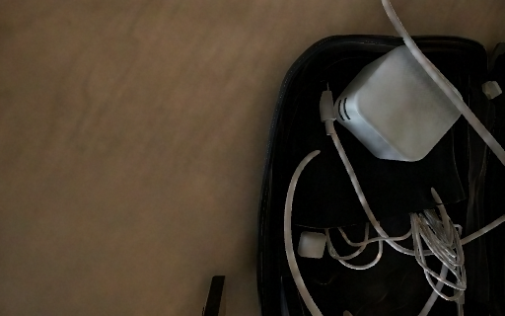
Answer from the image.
range to point x=239, y=309 from gripper tips: 2 centimetres
wrist-cam gripper alignment to point x=320, y=181: right 4 centimetres and up 6 centimetres
left/right shift for point x=460, y=166: right 13 centimetres
point x=460, y=166 distance along gripper axis: 3 centimetres
in-hand camera vertical offset from the gripper axis to point x=460, y=166: up 7 centimetres
